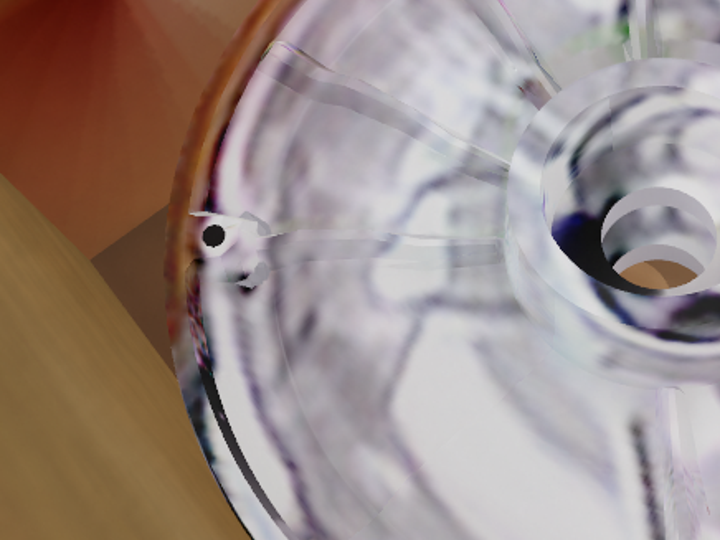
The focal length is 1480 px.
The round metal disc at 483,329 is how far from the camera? Approximately 214 mm.
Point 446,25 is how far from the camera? Approximately 228 mm.
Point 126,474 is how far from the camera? Approximately 209 mm.
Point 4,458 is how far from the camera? Approximately 152 mm.
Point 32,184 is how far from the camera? Approximately 389 mm.
